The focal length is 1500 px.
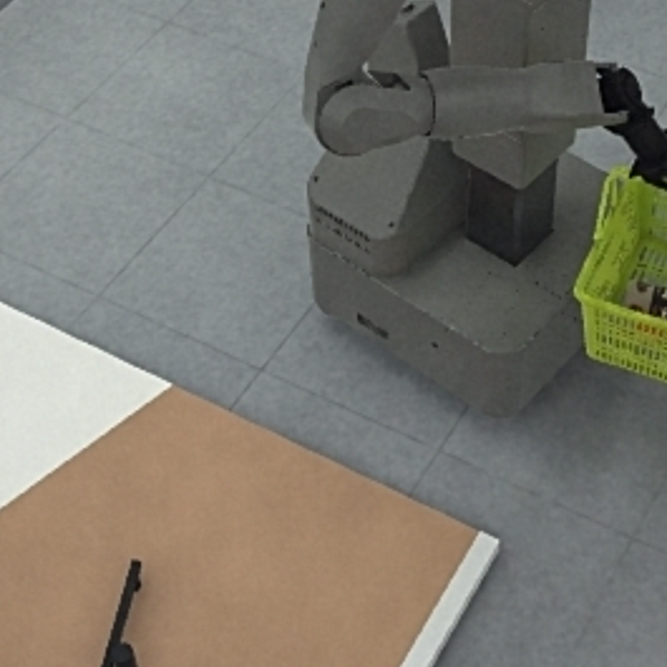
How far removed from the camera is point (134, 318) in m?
3.036

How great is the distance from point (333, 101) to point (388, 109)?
0.078 m

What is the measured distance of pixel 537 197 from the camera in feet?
8.715

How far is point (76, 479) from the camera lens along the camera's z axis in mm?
2762

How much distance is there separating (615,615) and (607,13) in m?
1.628

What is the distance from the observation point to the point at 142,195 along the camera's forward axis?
3255mm

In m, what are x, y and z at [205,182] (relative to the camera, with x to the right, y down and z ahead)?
(-0.278, -0.328, 3.271)

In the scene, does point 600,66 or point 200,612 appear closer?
point 600,66

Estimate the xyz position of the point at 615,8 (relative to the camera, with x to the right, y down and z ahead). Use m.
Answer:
(0.688, -0.794, 3.589)

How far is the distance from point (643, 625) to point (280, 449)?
2.361ft

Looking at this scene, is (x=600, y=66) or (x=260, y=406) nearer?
(x=600, y=66)

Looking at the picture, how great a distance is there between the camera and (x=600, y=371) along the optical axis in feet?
9.480

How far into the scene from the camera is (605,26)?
354.8 centimetres

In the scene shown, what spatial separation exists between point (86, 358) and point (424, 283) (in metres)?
0.684

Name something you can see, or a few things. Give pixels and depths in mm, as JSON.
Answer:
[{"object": "green basket", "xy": [610, 245], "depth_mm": 2501}]

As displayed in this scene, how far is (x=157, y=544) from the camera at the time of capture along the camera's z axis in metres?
2.666

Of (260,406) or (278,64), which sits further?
(278,64)

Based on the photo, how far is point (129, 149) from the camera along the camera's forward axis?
3347 mm
